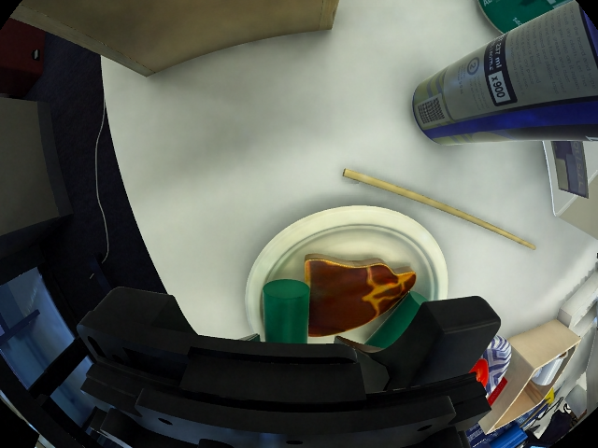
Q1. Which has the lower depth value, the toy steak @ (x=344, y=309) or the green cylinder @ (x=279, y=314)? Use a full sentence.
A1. Between the toy steak @ (x=344, y=309) and the green cylinder @ (x=279, y=314), the lens is nearest to the green cylinder.

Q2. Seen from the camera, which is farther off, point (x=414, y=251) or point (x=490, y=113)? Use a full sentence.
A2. From the camera's viewpoint, the farther of point (x=414, y=251) and point (x=490, y=113) is point (x=414, y=251).

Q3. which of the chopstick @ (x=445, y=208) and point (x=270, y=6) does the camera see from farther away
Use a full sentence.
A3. Between the chopstick @ (x=445, y=208) and point (x=270, y=6), the object deeper in the scene is the chopstick @ (x=445, y=208).

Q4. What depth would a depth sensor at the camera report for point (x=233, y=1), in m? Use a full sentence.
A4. By my estimate, point (x=233, y=1) is 0.084 metres from the camera.

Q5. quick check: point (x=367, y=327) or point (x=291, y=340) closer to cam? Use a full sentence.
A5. Of point (x=367, y=327) and point (x=291, y=340), the camera is closer to point (x=291, y=340).

